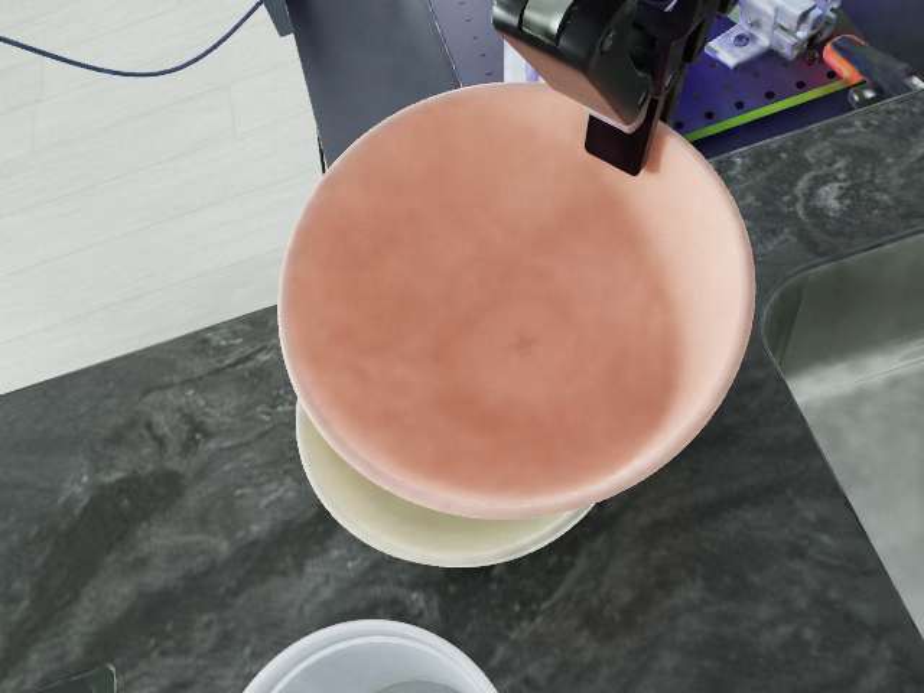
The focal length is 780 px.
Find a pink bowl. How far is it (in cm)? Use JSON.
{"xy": [428, 280], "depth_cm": 31.5}
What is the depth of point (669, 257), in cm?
28.3
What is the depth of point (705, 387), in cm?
23.8
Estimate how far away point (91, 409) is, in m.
0.47
